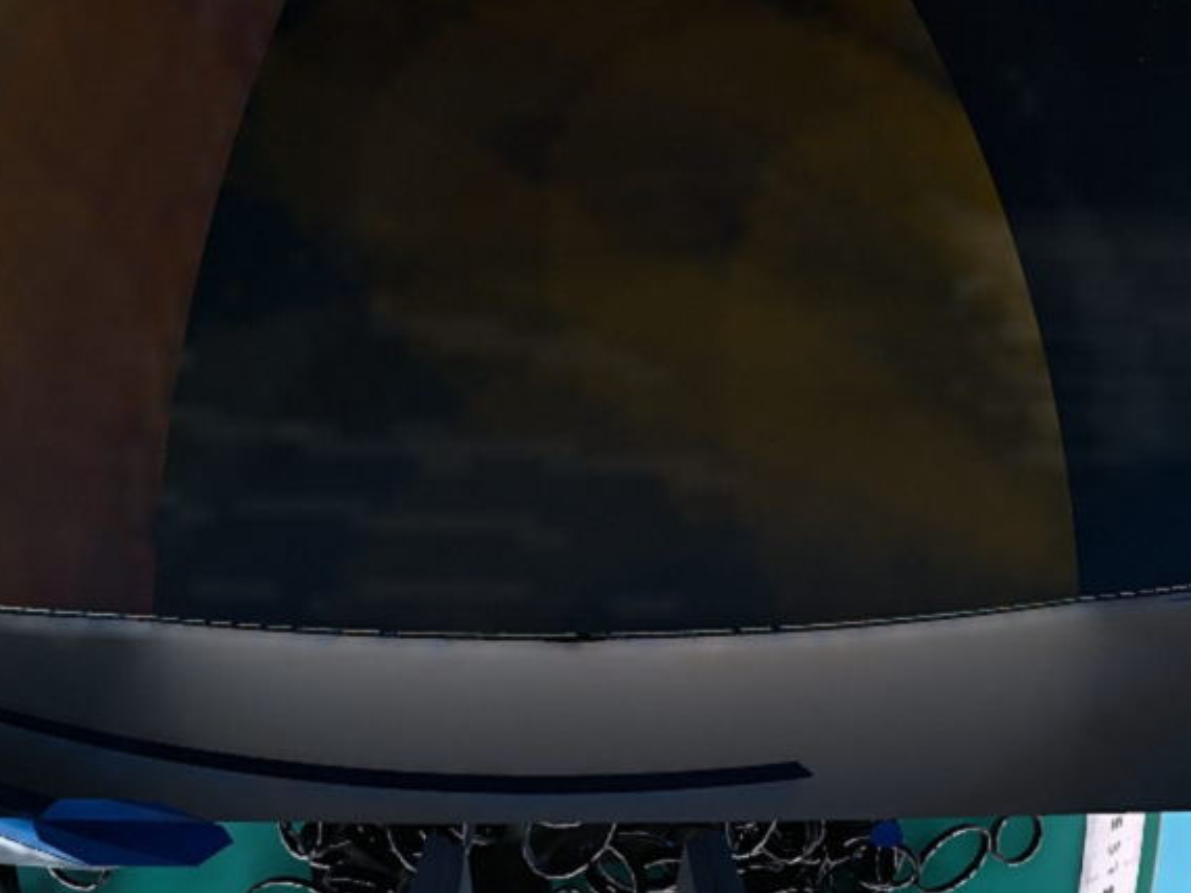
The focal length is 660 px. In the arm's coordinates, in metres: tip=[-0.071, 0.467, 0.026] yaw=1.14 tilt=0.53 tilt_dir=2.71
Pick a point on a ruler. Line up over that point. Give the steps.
Ruler: pixel (1116, 835)
Where the gripper would land: (567, 804)
Offset right in the picture ≈ 0.208 m
Offset up in the picture ≈ -0.048 m
Picture right, in the arm's axes = (cos(yaw), sin(yaw)) = (cos(1.14), sin(1.14)) = (0.418, 0.909)
Picture up, in the arm's axes = (-sin(yaw), cos(yaw)) = (-0.909, 0.418)
Move = offset right × picture right + offset up × picture up = 0.208 × (0.418, 0.909) + (-0.048) × (-0.909, 0.418) = (0.131, 0.169) m
New position = tip + move = (-0.071, 0.467) + (0.131, 0.169) = (0.060, 0.636) m
Distance to move = √(0.131² + 0.169²) = 0.214 m
Already lined up (within 0.02 m)? 0.214 ≥ 0.02, so no
